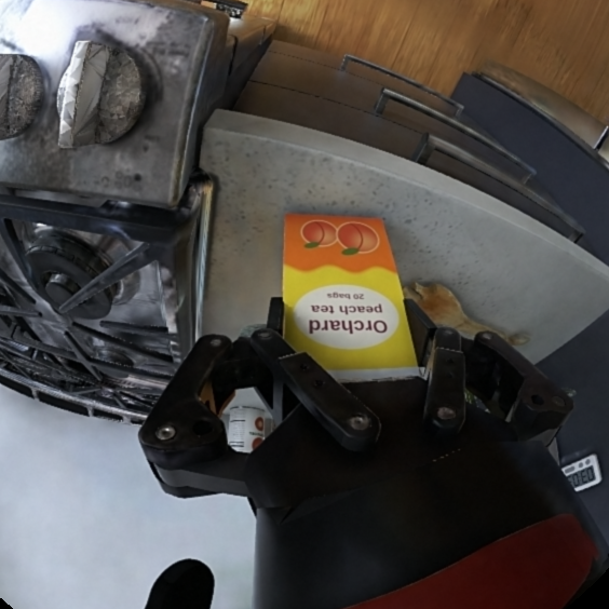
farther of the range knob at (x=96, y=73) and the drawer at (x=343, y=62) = drawer
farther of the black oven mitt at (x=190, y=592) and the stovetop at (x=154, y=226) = black oven mitt
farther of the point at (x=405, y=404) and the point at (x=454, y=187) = point at (x=454, y=187)
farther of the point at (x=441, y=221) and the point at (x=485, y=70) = point at (x=485, y=70)
